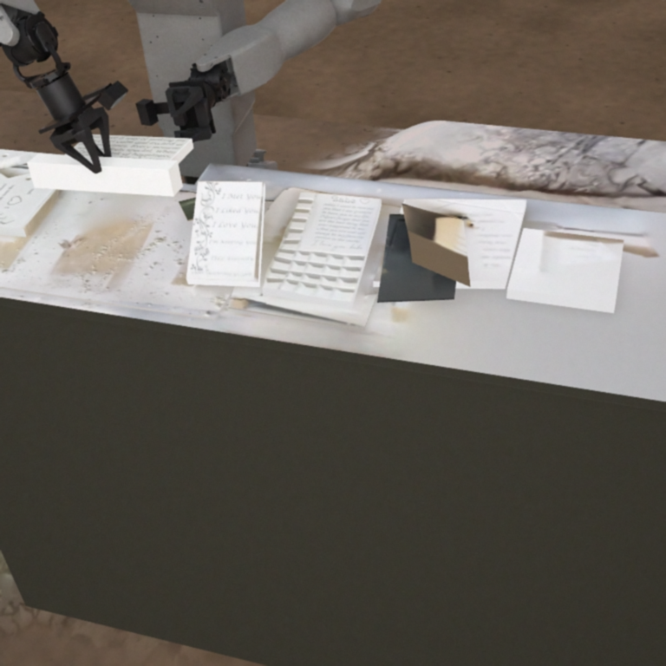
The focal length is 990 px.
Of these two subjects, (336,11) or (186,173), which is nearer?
(336,11)

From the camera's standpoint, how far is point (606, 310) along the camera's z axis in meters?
1.522

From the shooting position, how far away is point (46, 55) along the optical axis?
1493 millimetres

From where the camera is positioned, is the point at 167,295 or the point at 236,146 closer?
the point at 167,295

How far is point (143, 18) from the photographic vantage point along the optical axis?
2036 mm

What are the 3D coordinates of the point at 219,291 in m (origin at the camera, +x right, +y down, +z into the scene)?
(-0.184, -0.067, 1.611)

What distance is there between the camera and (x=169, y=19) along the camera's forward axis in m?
2.022

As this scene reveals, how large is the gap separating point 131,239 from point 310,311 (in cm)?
38.9

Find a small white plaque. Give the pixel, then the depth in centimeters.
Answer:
(233, 225), 164.3 centimeters

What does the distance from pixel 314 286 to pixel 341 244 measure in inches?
4.52

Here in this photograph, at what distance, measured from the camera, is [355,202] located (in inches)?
68.41

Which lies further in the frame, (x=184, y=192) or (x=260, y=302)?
(x=184, y=192)

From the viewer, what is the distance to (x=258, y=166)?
2560 mm

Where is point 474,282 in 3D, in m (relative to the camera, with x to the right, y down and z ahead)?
(0.224, -0.080, 1.558)

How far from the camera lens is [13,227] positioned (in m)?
1.755

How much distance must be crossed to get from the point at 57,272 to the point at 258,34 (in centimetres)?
62.5

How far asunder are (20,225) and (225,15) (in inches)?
24.67

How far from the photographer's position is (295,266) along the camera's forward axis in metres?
1.619
